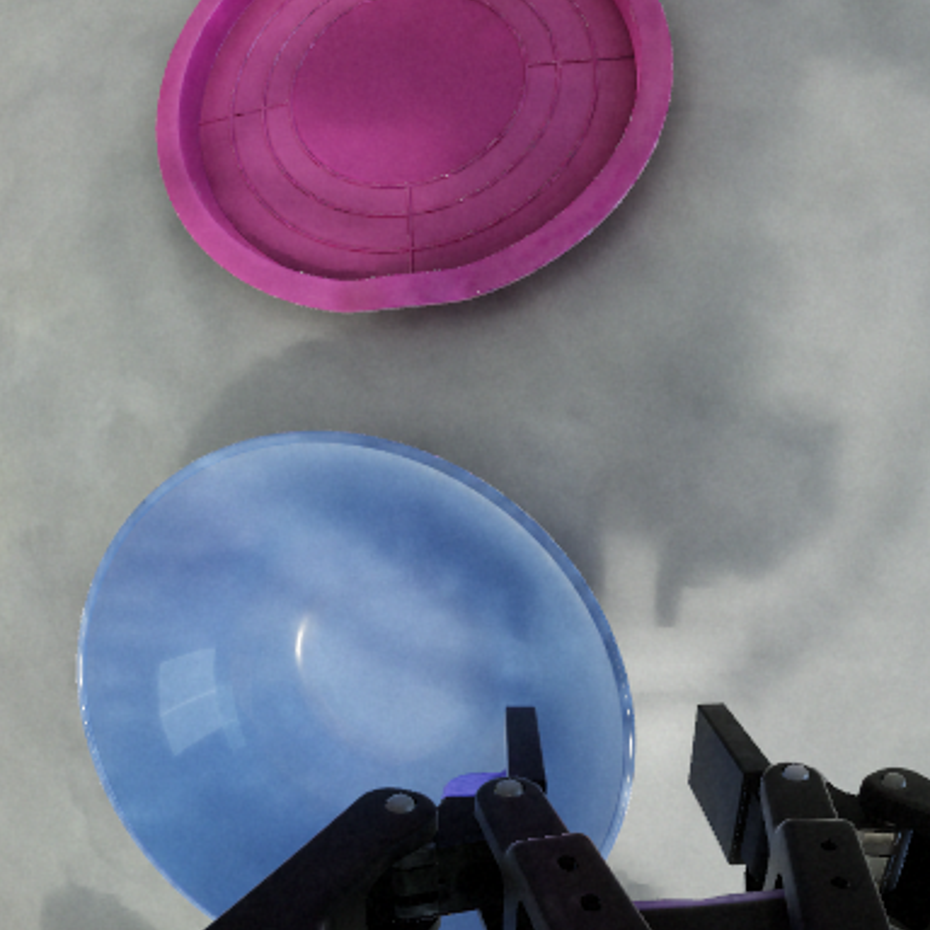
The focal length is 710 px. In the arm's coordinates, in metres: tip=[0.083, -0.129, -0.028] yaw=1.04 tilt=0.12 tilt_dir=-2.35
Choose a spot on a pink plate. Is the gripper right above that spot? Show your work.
Pink plate: pixel (439, 88)
Spot straight below the gripper: (615, 716)
Error right in the picture ≈ -0.055 m
Error up in the picture ≈ 0.193 m
Picture right, in the arm's axes = (cos(yaw), sin(yaw)) = (cos(1.04), sin(1.04)) = (0.506, 0.862)
Picture up, in the arm's axes = (-sin(yaw), cos(yaw)) = (-0.862, 0.506)
Move = error right · picture right + error up · picture up = -0.055 · (0.506, 0.862) + 0.193 · (-0.862, 0.506) = (-0.194, 0.050) m
New position = tip + move = (0.083, -0.129) + (-0.194, 0.050) = (-0.111, -0.079) m
Distance to move = √((-0.194)² + 0.050²) = 0.200 m
Lined up (within 0.02 m)? 0.200 ≥ 0.02, so no
